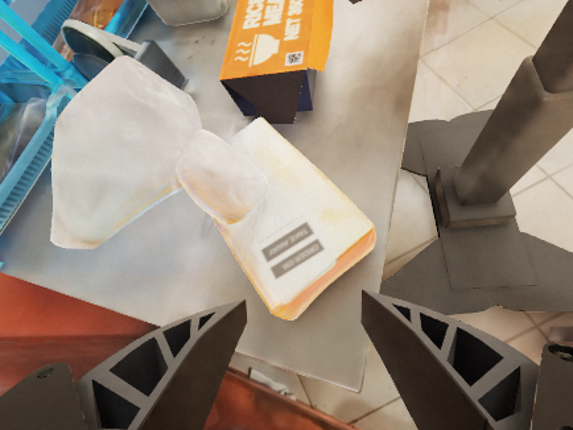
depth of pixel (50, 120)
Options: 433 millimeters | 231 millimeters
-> 433 millimeters
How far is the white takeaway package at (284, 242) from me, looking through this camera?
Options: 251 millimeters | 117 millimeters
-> 251 millimeters
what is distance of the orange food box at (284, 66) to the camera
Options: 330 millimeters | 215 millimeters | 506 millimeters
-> 330 millimeters
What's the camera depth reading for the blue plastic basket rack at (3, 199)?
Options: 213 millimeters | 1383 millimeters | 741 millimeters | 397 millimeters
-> 397 millimeters
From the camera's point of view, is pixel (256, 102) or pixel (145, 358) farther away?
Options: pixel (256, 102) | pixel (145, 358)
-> pixel (256, 102)
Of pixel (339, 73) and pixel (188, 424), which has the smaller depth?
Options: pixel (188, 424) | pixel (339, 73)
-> pixel (188, 424)
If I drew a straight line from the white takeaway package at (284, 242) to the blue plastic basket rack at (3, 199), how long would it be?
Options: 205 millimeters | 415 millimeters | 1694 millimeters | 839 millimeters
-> 415 millimeters
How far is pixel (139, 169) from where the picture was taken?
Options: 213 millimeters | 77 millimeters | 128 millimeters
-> 213 millimeters
